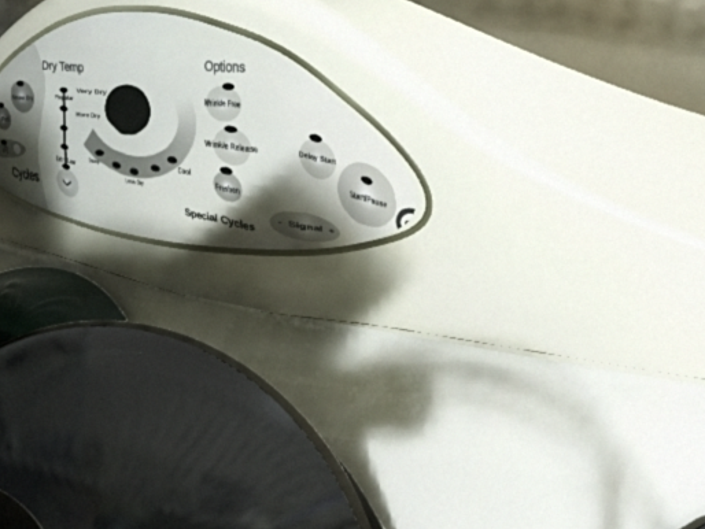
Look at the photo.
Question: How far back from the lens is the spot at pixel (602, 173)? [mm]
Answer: 258 mm.

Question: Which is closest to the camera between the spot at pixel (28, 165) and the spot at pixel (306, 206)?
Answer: The spot at pixel (306, 206).

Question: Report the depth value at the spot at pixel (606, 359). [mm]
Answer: 285 mm.

